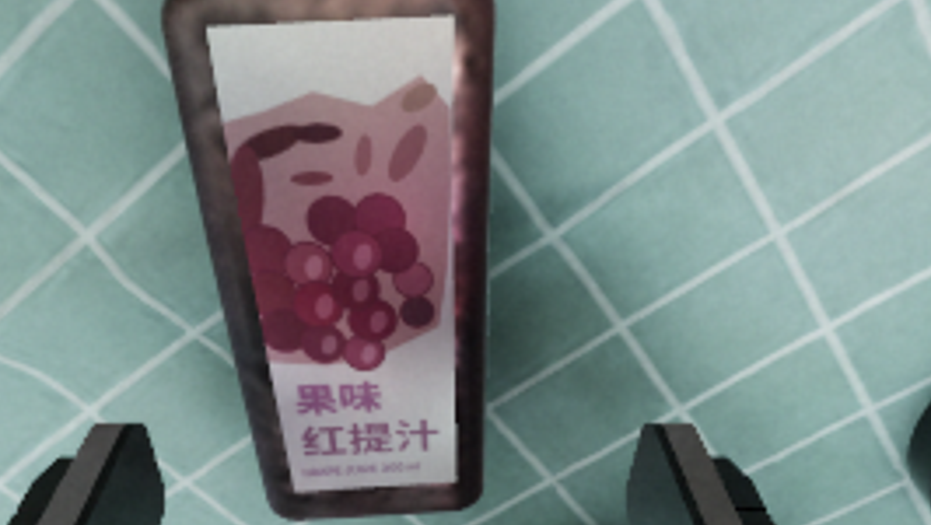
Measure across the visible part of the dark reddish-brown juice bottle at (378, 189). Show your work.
Actual size ≈ 5.8 cm
Endpoints: (196, 189), (489, 189)
Apparent size = 489 - 196 = 293 px
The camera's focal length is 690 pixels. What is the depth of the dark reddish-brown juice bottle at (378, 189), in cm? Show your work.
Distance = focal length * actual size / apparent size = 690 * 5.8 / 293 = 13.7 cm
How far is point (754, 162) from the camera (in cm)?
17.3
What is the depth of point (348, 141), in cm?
12.8
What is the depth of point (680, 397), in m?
0.214
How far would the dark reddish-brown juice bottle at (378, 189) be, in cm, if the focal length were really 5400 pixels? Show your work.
Distance = focal length * actual size / apparent size = 5400 * 5.8 / 293 = 106.9 cm
